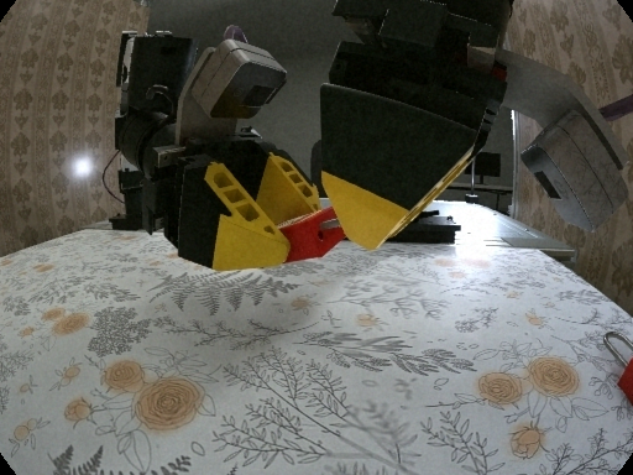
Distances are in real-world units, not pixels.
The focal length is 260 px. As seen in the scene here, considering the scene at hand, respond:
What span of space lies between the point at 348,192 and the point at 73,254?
1.768 ft

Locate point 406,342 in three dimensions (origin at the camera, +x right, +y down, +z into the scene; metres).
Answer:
(0.058, 0.068, 0.155)

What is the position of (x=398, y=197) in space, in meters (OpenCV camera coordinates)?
(0.027, -0.013, 0.084)

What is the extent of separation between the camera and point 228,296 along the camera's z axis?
22.6 centimetres

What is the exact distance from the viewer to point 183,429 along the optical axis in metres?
0.09

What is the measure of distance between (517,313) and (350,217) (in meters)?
0.18

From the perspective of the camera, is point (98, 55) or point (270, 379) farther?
point (98, 55)

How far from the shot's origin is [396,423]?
95 millimetres

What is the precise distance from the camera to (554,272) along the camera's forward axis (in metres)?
0.23

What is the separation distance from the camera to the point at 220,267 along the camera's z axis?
0.438 feet

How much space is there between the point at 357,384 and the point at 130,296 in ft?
0.75

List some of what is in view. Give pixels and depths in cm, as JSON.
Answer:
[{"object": "red padlock", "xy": [305, 229], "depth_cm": 13.1}]

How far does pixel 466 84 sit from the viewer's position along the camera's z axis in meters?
0.07

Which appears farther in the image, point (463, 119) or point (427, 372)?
point (427, 372)

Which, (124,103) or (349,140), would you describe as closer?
(349,140)

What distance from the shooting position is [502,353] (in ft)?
0.42

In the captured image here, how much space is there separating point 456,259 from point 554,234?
294 mm

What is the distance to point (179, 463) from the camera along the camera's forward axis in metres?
0.07
